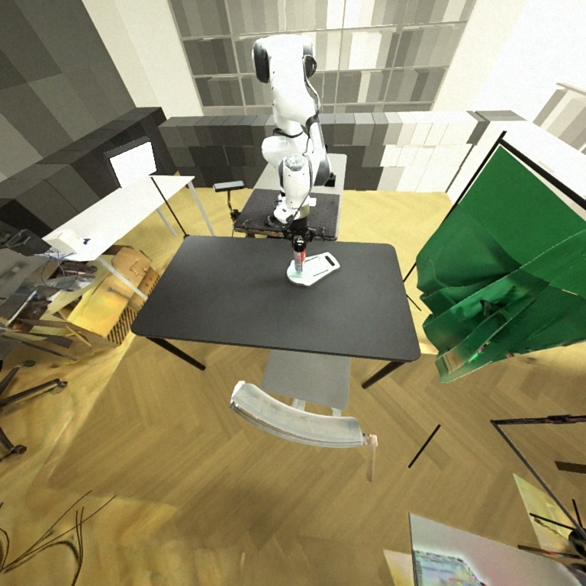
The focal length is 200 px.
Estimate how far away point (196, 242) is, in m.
1.254
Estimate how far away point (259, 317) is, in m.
0.932
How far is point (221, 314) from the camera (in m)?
0.949
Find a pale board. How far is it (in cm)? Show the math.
Position in the image: (315, 268)
Edges: (287, 277), (339, 264)
Size in the image = √((339 − 287)² + (277 − 264)²) = 54 px
True size ≈ 28.5 cm
Distance = focal length × true size ÷ size in the image = 200 × 28.5 ÷ 54 = 105.6 cm
